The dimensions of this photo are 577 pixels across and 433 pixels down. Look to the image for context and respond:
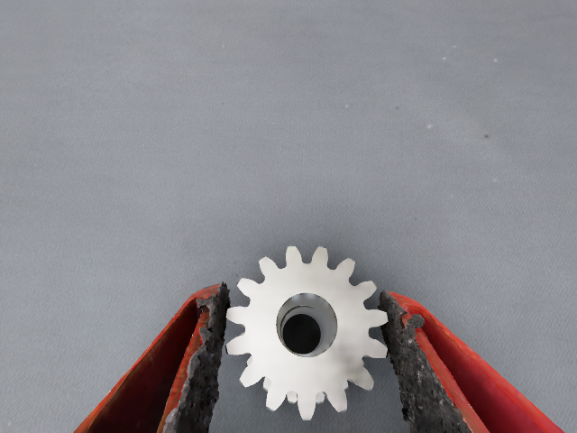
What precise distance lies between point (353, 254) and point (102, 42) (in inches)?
7.25

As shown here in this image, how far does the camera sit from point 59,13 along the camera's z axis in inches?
7.79

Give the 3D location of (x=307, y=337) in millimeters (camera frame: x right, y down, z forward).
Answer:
(8, 48, 130)

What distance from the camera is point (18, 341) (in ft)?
0.425

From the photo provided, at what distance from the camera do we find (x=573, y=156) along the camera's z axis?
0.530 feet

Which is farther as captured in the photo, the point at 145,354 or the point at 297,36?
the point at 297,36

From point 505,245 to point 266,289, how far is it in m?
0.116

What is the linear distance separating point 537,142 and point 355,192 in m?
0.097

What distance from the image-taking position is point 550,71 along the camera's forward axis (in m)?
0.182

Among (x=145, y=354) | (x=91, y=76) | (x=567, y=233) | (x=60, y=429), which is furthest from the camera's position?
(x=91, y=76)

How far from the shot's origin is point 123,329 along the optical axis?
0.431ft

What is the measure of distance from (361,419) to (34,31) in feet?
0.862

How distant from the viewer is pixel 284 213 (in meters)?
0.150

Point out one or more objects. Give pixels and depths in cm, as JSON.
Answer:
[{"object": "gear", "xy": [280, 299], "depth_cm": 8.6}]

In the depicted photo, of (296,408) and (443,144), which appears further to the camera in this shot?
(443,144)

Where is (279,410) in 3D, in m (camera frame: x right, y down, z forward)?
(-0.003, 0.071, 0.121)

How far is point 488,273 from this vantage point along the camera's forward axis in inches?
5.51

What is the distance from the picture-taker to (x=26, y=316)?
0.436 feet
